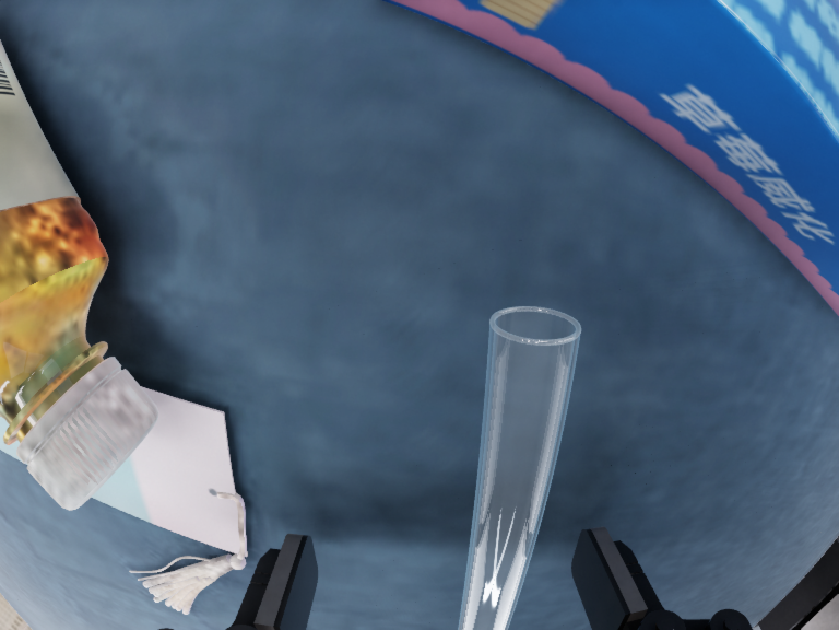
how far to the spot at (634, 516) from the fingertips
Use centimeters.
7.0 cm
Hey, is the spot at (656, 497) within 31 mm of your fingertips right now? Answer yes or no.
No
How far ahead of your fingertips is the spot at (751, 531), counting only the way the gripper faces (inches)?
0.4 in
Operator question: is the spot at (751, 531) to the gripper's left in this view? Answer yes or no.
No
